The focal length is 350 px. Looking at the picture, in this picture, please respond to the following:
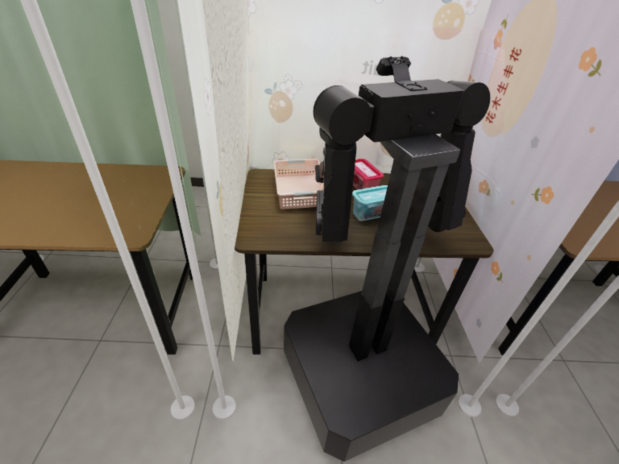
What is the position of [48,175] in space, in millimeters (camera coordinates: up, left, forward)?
(257, 1179, 1572)

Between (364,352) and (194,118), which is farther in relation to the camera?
(194,118)

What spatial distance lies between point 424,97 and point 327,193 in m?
0.35

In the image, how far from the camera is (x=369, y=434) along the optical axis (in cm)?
127.4

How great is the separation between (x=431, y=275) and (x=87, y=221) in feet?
6.29

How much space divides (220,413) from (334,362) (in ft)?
1.81

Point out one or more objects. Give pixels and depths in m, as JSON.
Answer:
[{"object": "pink basket", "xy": [296, 185], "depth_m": 1.611}]

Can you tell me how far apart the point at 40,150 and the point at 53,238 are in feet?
2.21

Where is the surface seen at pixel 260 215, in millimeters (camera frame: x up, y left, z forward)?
(68, 200, 1429)

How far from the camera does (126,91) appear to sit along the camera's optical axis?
4.862 ft

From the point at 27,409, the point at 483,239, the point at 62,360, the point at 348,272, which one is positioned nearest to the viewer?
the point at 483,239

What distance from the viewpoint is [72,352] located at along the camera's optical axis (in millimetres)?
1706

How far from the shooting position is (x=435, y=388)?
140.2 cm

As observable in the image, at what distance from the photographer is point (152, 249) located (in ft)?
7.55

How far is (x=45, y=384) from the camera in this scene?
1.58m

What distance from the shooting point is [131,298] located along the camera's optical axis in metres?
1.98

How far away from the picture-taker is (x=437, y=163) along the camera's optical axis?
0.92 m

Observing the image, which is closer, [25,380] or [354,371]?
[354,371]
